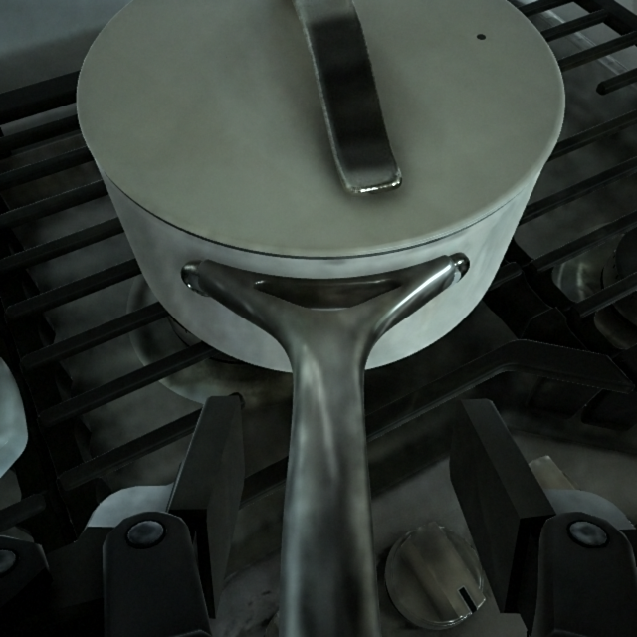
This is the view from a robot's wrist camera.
For the log: distance between the hob grate at pixel (56,408) and the hob knob at pixel (430,598)?
Answer:
19.4 cm
Between the surface at (310,157) and the surface at (413,497), which is further from where the shot was taken?
Answer:
The surface at (413,497)
Checking: how far is the hob knob at pixel (430,598) from my camera right now?
Answer:
25.9 cm
